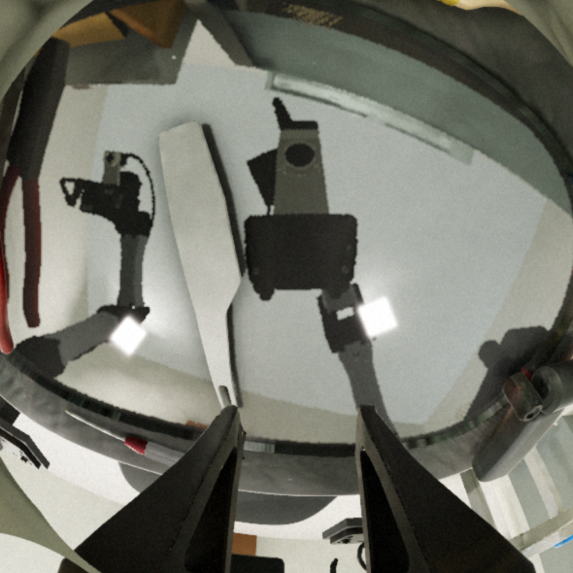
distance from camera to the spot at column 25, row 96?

The spot at column 25, row 96 sits about 7.9 centimetres away.

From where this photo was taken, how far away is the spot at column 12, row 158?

It's 9.4 centimetres away.

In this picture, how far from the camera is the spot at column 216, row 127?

9.5 centimetres or so.

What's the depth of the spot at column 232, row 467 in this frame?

Around 8.1 centimetres.

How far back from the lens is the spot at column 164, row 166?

The camera is 9.5 centimetres from the spot at column 164, row 166.

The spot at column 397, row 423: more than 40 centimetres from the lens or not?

Nope

